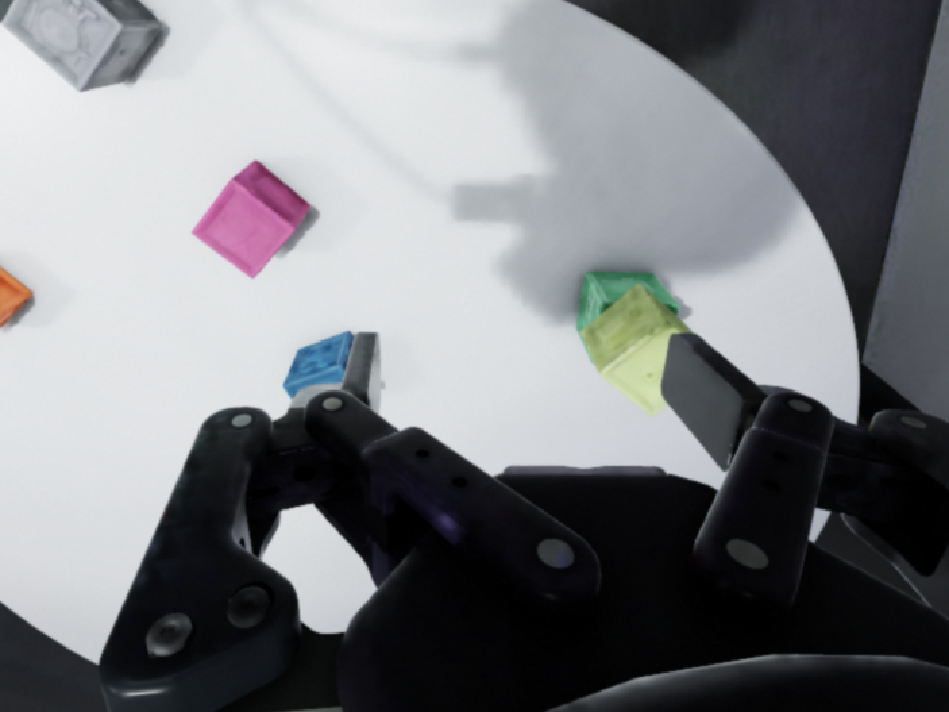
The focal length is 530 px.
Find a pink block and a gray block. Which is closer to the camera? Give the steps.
Pink block: pixel (274, 214), depth ≈ 36.3 cm
Gray block: pixel (80, 26), depth ≈ 31.9 cm
Compare the depths: 31.9 < 36.3
Closer: gray block
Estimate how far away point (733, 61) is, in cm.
101.1
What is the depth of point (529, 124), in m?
0.377
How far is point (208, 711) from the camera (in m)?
0.065
